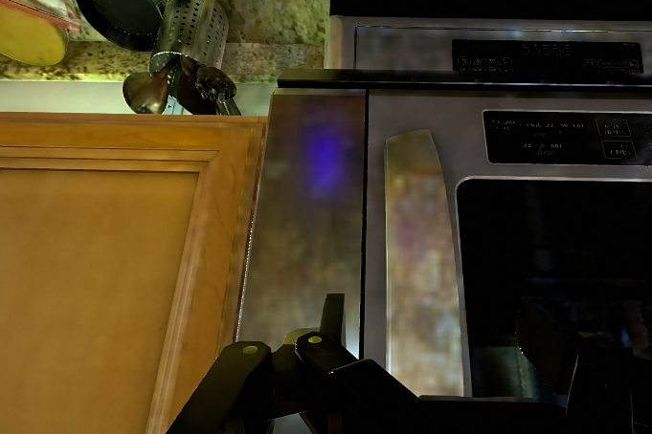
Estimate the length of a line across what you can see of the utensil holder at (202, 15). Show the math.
Real span ≈ 13.8 cm
Opposite edges: (156, 38), (226, 38)
Apparent span = 226 − 156 = 70 px
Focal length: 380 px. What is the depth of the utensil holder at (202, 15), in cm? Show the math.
Distance = focal length × real span ÷ apparent span = 380 × 13.8 ÷ 70 = 74.9 cm
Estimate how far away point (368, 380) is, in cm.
9.1
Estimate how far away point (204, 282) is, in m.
0.32
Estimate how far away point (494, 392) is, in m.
0.21
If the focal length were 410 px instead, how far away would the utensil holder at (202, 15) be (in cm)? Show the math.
Distance = focal length × real span ÷ apparent span = 410 × 13.8 ÷ 70 = 80.8 cm
